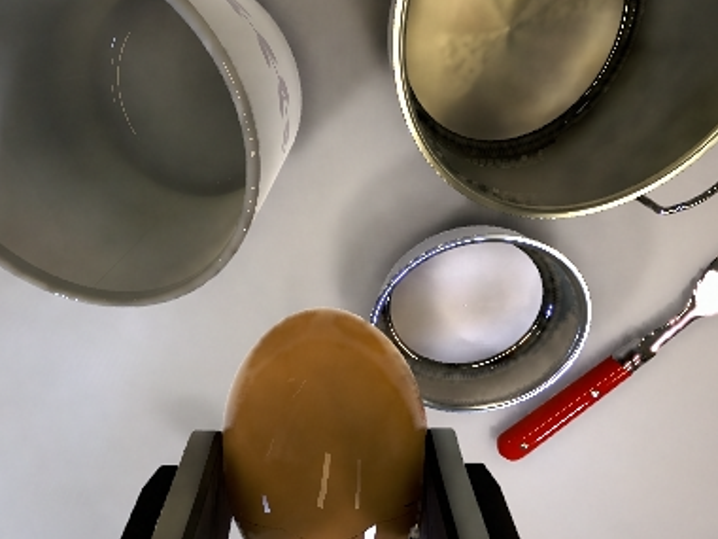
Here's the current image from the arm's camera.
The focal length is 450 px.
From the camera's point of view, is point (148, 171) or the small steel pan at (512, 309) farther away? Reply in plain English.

The more distant is the small steel pan at (512, 309).

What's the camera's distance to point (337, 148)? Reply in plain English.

Roughly 8 in from the viewpoint.

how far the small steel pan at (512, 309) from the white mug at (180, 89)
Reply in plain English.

Estimated: 7 in.

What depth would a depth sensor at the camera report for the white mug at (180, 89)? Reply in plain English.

Its depth is about 7 in.

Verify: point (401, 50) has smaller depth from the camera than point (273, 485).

no

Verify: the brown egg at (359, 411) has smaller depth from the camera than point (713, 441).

yes

